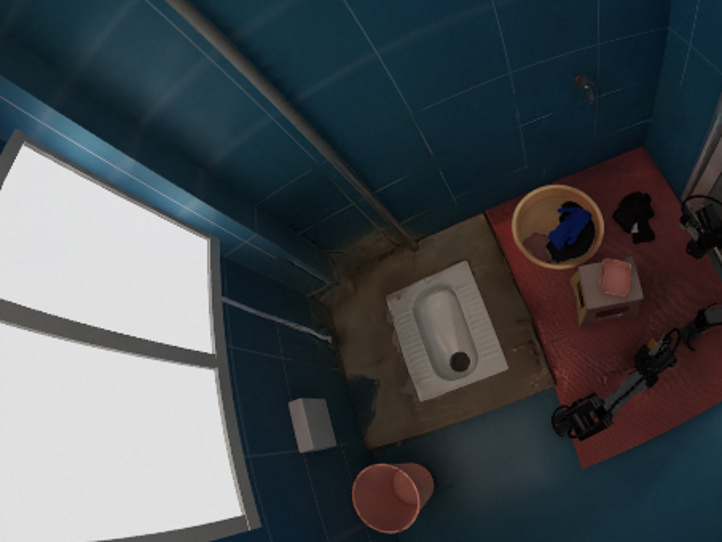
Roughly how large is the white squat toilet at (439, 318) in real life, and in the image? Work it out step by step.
Real size ≈ 47.9 cm
Opposite edges: (425, 280), (464, 385)
Apparent size = √((464 − 425)² + (385 − 280)²) = 112 px
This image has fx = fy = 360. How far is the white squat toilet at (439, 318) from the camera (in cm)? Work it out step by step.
Distance = focal length × real size ÷ apparent size = 360 × 47.9 ÷ 112 = 154.0 cm
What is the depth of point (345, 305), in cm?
168.1
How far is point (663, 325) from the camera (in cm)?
117.4
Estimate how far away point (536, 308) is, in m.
1.39
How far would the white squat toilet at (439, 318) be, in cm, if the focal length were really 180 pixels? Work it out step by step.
Distance = focal length × real size ÷ apparent size = 180 × 47.9 ÷ 112 = 77.0 cm
